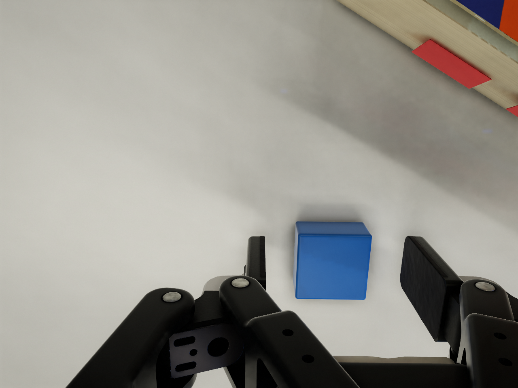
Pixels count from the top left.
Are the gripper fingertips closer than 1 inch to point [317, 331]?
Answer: no
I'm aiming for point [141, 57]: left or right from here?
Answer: left
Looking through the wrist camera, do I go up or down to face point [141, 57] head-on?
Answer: up
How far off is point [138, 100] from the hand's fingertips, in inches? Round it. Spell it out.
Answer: four inches
